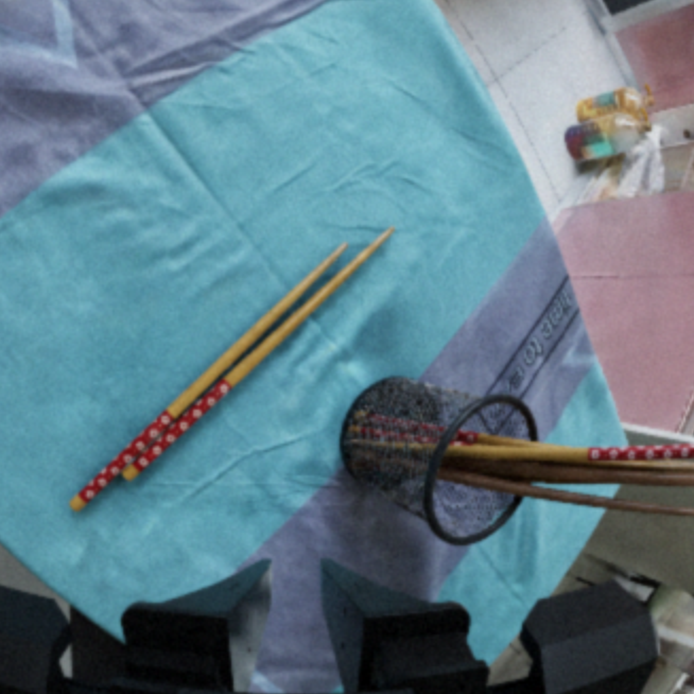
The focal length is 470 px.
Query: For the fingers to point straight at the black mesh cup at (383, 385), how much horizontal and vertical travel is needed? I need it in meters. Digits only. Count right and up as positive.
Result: +0.060, +0.044
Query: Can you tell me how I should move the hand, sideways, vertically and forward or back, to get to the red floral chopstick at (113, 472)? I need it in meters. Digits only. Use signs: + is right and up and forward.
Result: -0.105, +0.006, +0.077
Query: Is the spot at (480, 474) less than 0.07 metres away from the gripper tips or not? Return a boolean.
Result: false
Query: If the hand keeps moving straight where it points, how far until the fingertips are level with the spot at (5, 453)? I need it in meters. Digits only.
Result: 0.059
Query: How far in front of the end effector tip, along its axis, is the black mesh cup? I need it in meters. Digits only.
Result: 0.156
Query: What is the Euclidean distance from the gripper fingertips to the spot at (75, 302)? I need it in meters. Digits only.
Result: 0.178
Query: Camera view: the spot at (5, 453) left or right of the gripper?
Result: left
